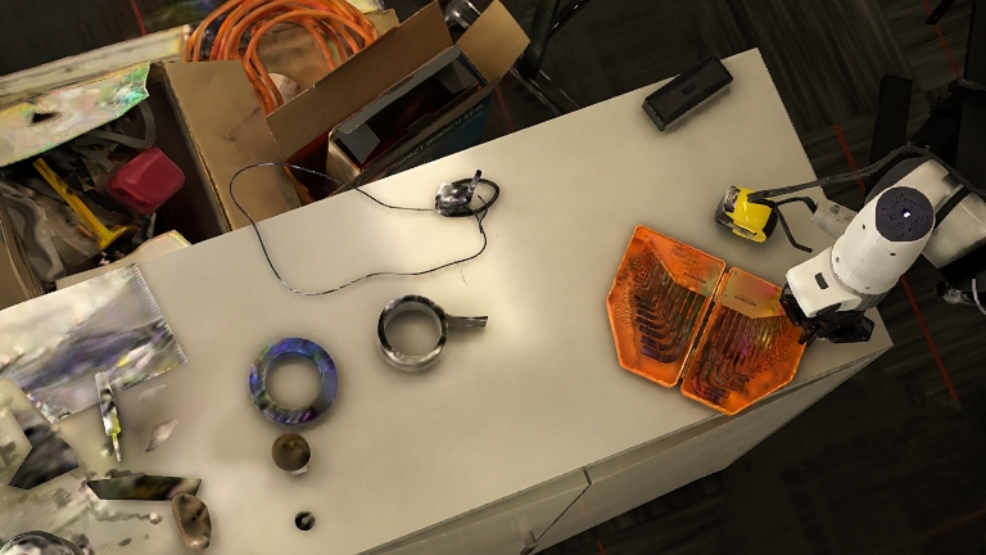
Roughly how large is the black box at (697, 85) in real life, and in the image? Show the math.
Actual size ≈ 12.7 cm
Endpoints: (649, 117), (725, 67)
Size in the image = √((725 - 649)² + (117 - 67)²) = 91 px
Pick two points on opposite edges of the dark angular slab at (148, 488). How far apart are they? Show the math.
Actual size ≈ 13.5 cm
Endpoints: (91, 488), (198, 488)
Size in the image = 198 - 91 = 107 px
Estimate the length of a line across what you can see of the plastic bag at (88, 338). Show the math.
Actual size ≈ 21.4 cm
Endpoints: (3, 377), (158, 307)
Size in the image = √((158 - 3)² + (377 - 307)²) = 170 px
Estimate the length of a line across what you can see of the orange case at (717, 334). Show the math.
Actual size ≈ 26.8 cm
Endpoints: (612, 286), (795, 370)
Size in the image = √((795 - 612)² + (370 - 286)²) = 201 px
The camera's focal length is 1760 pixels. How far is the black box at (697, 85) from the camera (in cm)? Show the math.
Distance from the camera = focal length · actual size / size in the image = 1760 · 12.7 / 91 = 245.6 cm
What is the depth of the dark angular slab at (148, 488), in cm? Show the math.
Distance from the camera = focal length · actual size / size in the image = 1760 · 13.5 / 107 = 222.1 cm
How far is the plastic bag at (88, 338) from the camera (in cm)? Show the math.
Distance from the camera = focal length · actual size / size in the image = 1760 · 21.4 / 170 = 221.6 cm
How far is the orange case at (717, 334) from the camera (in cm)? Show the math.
Distance from the camera = focal length · actual size / size in the image = 1760 · 26.8 / 201 = 234.7 cm
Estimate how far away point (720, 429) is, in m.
2.42
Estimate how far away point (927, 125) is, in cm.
276.3
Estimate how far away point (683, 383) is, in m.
2.31
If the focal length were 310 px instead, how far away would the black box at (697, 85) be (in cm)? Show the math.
Distance from the camera = focal length · actual size / size in the image = 310 · 12.7 / 91 = 43.3 cm
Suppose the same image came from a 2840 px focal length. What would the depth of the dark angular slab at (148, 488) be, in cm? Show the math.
Distance from the camera = focal length · actual size / size in the image = 2840 · 13.5 / 107 = 358.3 cm
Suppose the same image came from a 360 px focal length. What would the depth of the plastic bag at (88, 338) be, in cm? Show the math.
Distance from the camera = focal length · actual size / size in the image = 360 · 21.4 / 170 = 45.3 cm
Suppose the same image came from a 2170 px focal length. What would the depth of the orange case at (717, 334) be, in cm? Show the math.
Distance from the camera = focal length · actual size / size in the image = 2170 · 26.8 / 201 = 289.3 cm
